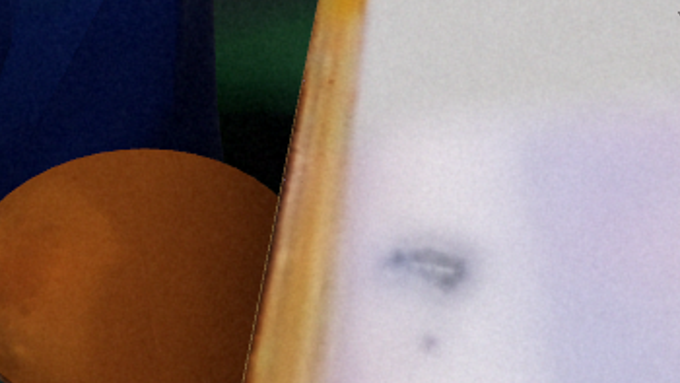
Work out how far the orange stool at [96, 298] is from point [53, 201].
107 mm.
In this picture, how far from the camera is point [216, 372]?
549 mm.
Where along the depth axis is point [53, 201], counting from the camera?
641 mm.
